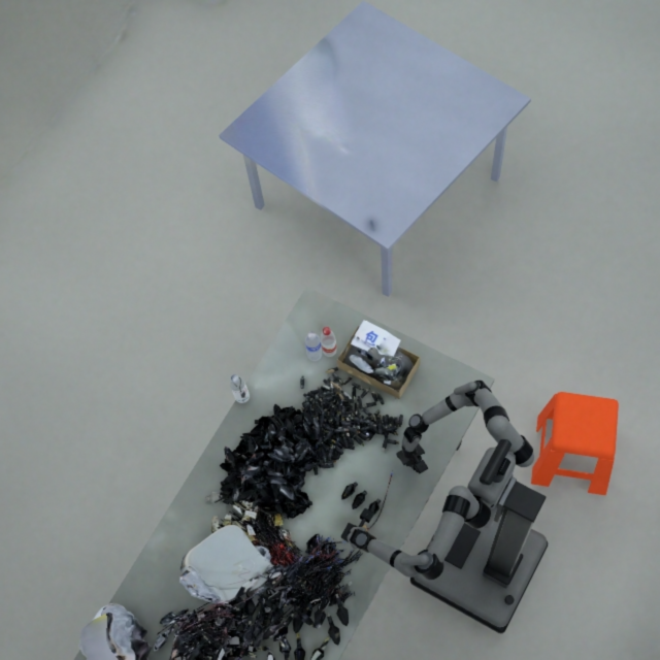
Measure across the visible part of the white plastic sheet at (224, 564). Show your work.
Physical size ≈ 27.2 cm
Edges: (202, 540), (249, 591)
Size in the image = √((249 − 202)² + (591 − 540)²) = 69 px
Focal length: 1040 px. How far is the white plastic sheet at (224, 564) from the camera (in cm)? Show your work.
Depth = focal length × physical size ÷ size in the image = 1040 × 27.2 ÷ 69 = 410.0 cm
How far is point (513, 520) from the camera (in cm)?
388.8
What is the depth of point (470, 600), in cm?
466.4
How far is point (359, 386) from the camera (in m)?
4.465
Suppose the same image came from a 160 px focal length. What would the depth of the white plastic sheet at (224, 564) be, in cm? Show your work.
Depth = focal length × physical size ÷ size in the image = 160 × 27.2 ÷ 69 = 63.1 cm
